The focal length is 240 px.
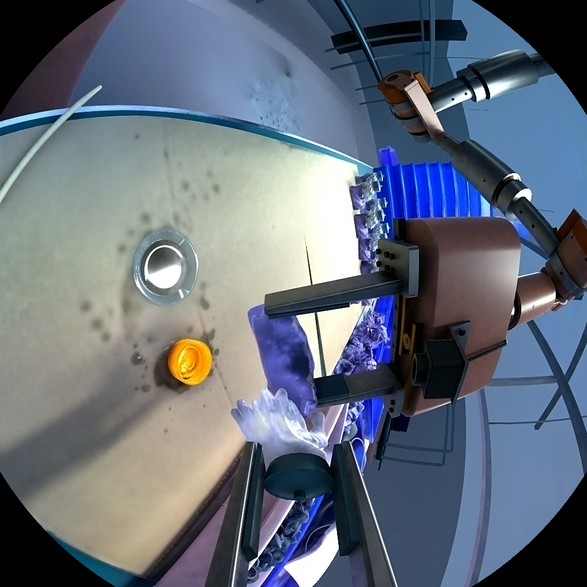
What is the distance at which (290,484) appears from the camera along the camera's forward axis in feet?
0.222

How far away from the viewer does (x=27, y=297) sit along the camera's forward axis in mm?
65

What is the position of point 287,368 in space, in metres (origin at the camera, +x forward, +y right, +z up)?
(0.127, -0.003, -0.041)

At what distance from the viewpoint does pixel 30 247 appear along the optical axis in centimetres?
6.4

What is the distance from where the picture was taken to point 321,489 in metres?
0.071

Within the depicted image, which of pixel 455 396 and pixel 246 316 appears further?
pixel 246 316

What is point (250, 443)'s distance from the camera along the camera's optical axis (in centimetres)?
7.8

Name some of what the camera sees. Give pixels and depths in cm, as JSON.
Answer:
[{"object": "blue tray", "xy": [398, 203], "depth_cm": 85.1}, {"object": "clear round lid", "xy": [171, 281], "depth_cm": 14.7}]

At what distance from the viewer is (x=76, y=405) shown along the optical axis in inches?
3.33

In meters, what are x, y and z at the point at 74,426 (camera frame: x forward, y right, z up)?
(0.080, -0.129, -0.078)

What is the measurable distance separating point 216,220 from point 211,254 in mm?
29

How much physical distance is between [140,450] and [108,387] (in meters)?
0.056

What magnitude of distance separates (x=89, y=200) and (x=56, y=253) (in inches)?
1.42

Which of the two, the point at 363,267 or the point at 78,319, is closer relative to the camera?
the point at 78,319

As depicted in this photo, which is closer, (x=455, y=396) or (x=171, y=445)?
(x=455, y=396)

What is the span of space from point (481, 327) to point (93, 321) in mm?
239

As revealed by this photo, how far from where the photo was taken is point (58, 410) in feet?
0.241

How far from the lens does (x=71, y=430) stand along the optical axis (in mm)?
78
